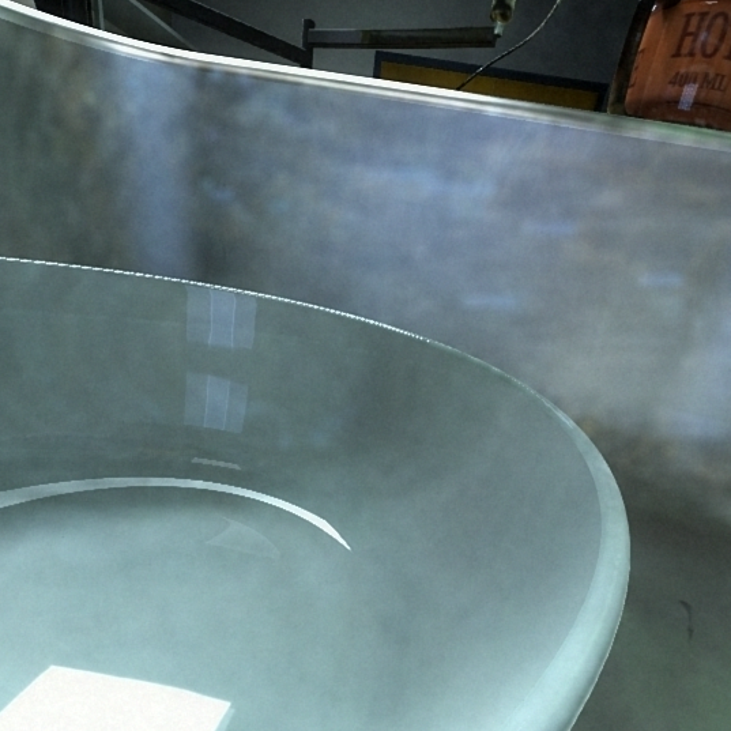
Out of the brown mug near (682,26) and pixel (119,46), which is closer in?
Pixel (119,46)
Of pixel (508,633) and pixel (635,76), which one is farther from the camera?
Pixel (635,76)
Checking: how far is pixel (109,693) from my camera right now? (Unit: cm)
7.6 centimeters
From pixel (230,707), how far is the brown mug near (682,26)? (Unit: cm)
50.9 centimeters
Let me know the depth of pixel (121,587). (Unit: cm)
10.4 centimeters
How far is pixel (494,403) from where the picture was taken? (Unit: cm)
10.6 centimeters
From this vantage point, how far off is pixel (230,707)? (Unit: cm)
7.7 centimeters
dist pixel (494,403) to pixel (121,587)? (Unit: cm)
9.9 centimeters
